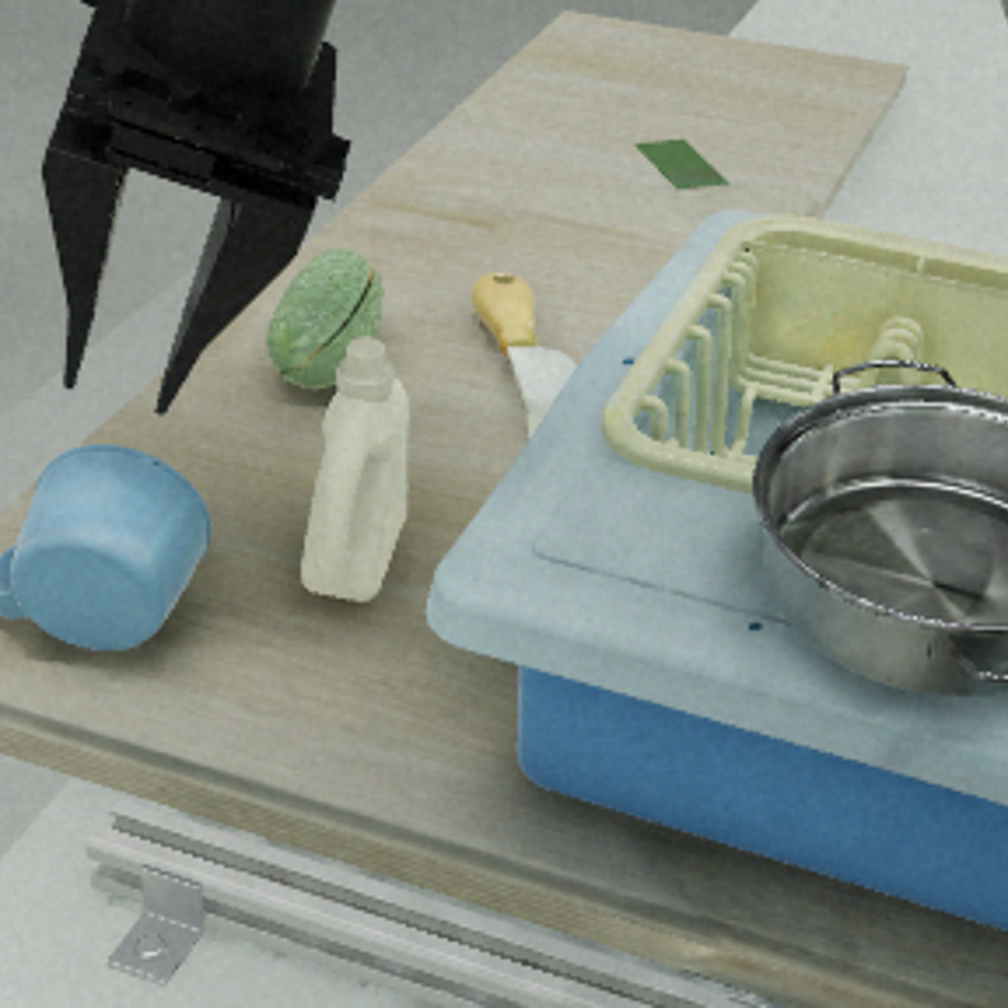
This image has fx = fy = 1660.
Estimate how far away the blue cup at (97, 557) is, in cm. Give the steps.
Physical size ~ 6.6 cm
Edge pixels: (52, 636), (154, 459)
Size in the image = sqrt((154 - 52)**2 + (636 - 459)**2) = 204 px
Distance from the camera = focal length * physical size / size in the image = 1660 * 6.6 / 204 = 53.7 cm
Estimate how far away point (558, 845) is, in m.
0.479
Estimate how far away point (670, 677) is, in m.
0.424
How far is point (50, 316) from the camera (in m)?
2.296
